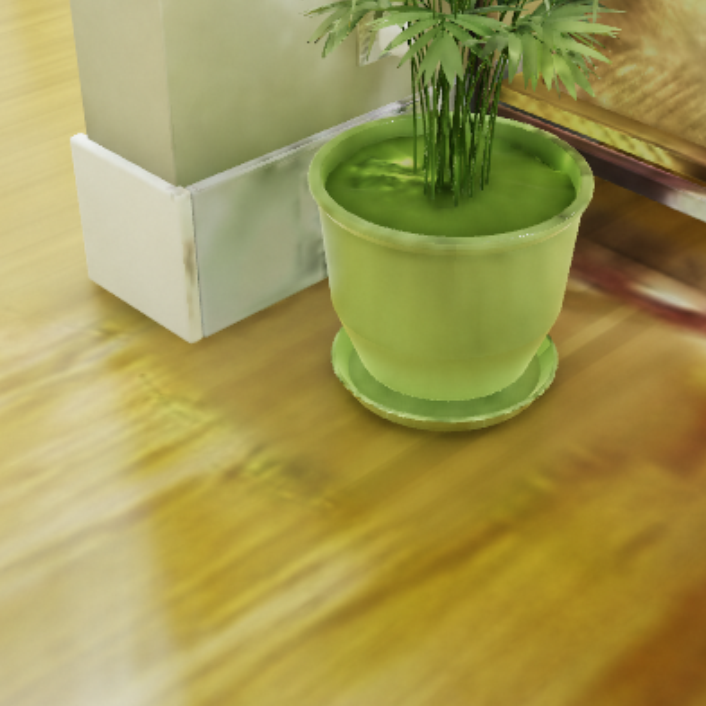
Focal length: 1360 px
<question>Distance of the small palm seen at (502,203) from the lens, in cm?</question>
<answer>It's 95.7 cm away.</answer>
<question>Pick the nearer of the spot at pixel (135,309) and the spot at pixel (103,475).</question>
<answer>The spot at pixel (103,475), by the look of it.</answer>
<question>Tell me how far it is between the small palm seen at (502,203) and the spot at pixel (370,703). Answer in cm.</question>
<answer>It's about 35.9 cm.</answer>
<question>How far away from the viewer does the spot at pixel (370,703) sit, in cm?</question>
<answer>Depth: 80.5 cm.</answer>
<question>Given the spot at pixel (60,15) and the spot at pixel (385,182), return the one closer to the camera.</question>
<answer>Going with the spot at pixel (385,182).</answer>
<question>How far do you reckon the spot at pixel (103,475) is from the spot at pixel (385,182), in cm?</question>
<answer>The distance is about 29.0 cm.</answer>
